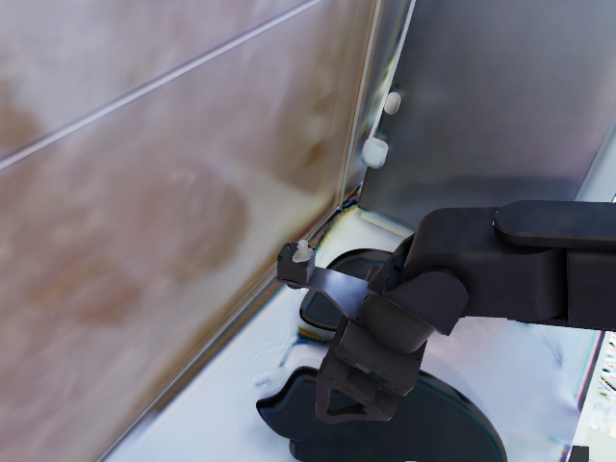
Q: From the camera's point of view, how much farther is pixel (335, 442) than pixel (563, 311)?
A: 26.4 cm.
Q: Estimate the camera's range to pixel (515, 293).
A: 49.5 cm.
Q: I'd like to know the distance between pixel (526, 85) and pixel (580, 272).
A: 52.9 cm.
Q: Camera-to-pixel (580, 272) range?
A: 46.6 cm.
